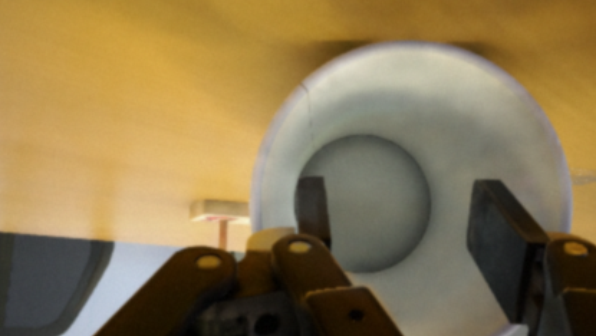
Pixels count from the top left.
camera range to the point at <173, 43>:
0.174 metres
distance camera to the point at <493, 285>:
0.153 metres
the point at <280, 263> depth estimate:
0.117 metres
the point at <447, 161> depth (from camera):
0.237 metres
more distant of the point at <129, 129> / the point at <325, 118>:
The point at <129, 129>
